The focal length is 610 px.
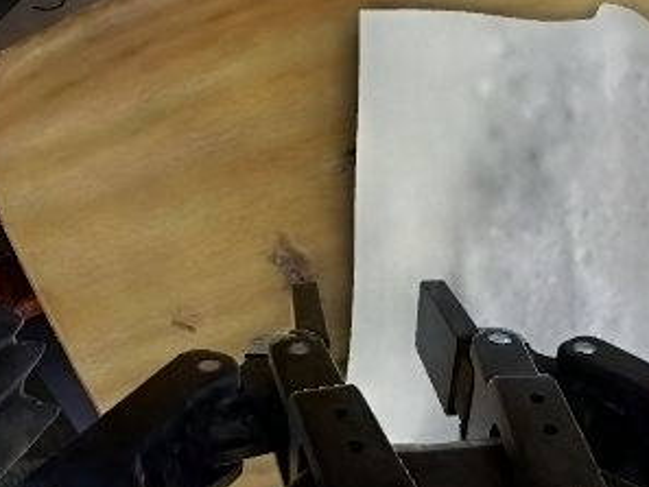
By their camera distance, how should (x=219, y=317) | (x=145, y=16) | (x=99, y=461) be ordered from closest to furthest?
(x=99, y=461)
(x=145, y=16)
(x=219, y=317)

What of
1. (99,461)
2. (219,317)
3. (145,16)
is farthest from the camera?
(219,317)

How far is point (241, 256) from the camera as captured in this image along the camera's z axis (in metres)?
0.188

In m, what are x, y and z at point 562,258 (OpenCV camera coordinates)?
(0.079, 0.005, 0.192)

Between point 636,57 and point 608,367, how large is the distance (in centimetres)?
11.1

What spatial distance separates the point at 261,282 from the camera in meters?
0.192

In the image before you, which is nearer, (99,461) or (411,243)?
(99,461)

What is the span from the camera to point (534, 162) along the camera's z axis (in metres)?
0.181

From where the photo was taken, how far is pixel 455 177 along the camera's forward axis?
180 millimetres

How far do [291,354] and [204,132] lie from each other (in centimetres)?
8.4

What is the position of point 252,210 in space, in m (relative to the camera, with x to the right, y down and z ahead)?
(-0.022, -0.010, 0.184)

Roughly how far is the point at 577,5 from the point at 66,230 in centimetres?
17.7

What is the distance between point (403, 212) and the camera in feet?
0.593

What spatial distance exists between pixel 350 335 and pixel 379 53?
0.090m

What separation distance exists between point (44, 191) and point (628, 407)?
17.2 cm

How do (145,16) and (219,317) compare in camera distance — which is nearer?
(145,16)

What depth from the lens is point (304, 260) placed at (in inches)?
7.49

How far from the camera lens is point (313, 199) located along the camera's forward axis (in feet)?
0.605

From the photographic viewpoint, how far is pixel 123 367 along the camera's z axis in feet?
0.649

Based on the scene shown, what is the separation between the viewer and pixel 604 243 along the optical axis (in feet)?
0.630

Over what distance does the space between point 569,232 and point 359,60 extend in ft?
0.285

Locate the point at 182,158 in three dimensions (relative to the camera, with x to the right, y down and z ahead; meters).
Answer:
(-0.042, -0.026, 0.178)

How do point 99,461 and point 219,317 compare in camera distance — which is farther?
point 219,317
